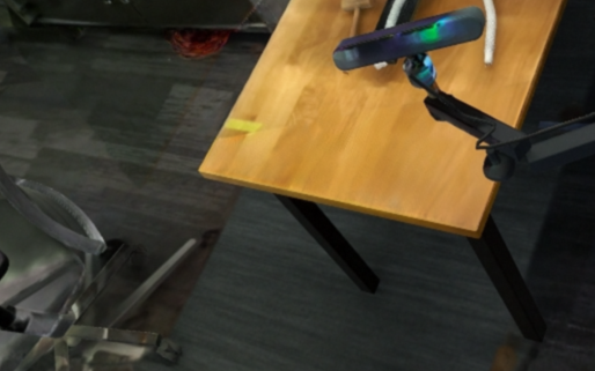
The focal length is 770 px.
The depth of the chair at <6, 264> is 1.7 metres.
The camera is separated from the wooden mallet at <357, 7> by 1.6 metres.
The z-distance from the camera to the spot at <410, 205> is 1.3 metres.
